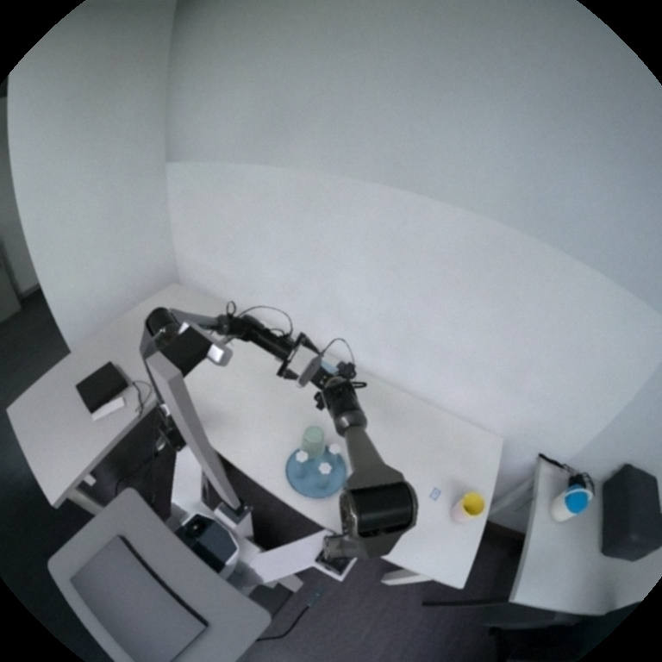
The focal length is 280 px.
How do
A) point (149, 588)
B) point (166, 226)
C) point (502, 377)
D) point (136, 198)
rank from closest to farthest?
point (149, 588) → point (502, 377) → point (136, 198) → point (166, 226)

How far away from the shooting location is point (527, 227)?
56.2 centimetres

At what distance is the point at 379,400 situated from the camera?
3.341 feet

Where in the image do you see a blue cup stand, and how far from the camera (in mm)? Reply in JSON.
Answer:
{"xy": [330, 476], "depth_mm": 765}

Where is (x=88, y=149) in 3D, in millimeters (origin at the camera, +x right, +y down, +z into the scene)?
(-1072, -802, 739)

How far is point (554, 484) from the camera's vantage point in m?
0.726

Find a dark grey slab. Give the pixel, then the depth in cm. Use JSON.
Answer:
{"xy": [126, 574], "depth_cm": 36.8}

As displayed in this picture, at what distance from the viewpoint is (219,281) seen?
135.1cm

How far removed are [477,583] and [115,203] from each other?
8.858 ft

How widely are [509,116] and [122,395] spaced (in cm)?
150.0

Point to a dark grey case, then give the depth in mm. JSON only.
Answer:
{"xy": [610, 485], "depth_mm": 609}

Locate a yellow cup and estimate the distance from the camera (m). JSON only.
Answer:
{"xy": [472, 507], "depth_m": 0.658}

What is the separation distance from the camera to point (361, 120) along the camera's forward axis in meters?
0.637

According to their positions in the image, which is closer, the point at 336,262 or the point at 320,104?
the point at 320,104

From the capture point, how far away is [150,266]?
1358 mm

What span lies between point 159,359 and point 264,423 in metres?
0.661

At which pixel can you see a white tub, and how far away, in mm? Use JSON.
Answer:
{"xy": [561, 505], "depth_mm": 599}

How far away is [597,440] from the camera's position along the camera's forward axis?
2.166ft

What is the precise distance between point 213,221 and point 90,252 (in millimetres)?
661

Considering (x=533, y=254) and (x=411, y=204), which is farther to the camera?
(x=411, y=204)

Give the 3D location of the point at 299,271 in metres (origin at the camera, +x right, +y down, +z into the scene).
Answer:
(-0.117, -0.223, 1.039)

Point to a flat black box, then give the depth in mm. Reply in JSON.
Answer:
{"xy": [91, 393], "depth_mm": 794}

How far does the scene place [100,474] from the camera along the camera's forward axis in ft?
3.842
